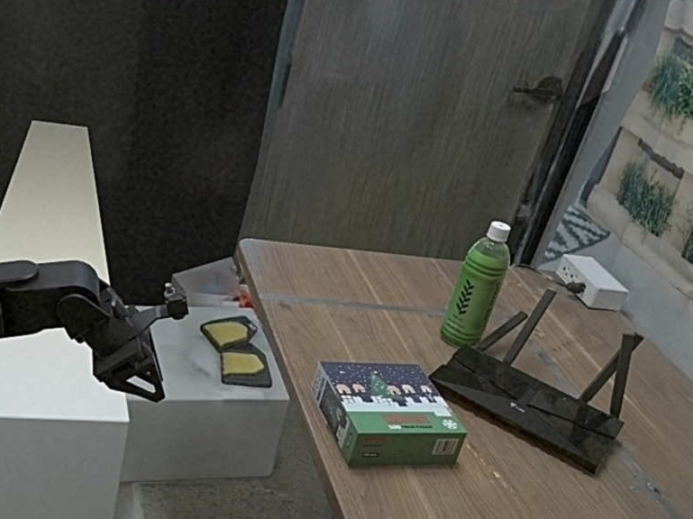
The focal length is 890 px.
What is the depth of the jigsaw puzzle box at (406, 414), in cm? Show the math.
True size ~ 17.5 cm
Edge pixels: (321, 414), (454, 414)
Size in the image = 454 - 321 = 133 px
Distance = focal length * true size / size in the image = 890 * 17.5 / 133 = 117.1 cm
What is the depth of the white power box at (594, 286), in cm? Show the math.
True size ~ 15.5 cm
Edge pixels: (562, 256), (619, 310)
Size in the image = sqrt((619 - 562)**2 + (310 - 256)**2) = 79 px
Distance = focal length * true size / size in the image = 890 * 15.5 / 79 = 174.6 cm
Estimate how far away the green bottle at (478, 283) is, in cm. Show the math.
True size ~ 18.2 cm
Edge pixels: (454, 345), (495, 241)
Size in the image = sqrt((495 - 454)**2 + (345 - 241)**2) = 112 px
Distance = focal length * true size / size in the image = 890 * 18.2 / 112 = 144.6 cm
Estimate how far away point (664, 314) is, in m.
1.609
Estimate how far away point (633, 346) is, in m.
1.276
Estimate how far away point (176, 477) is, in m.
2.356
